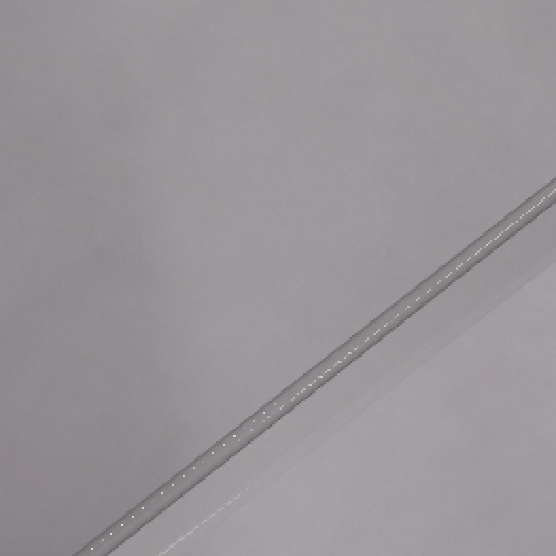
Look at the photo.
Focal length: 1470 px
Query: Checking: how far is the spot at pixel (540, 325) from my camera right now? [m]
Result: 0.27 metres
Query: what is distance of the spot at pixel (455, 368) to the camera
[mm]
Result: 273 millimetres
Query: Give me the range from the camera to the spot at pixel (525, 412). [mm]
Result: 270 millimetres
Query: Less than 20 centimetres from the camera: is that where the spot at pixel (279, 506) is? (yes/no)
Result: No
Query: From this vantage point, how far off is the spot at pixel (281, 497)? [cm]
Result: 27 centimetres
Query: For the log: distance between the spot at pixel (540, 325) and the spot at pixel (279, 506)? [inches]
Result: 2 inches
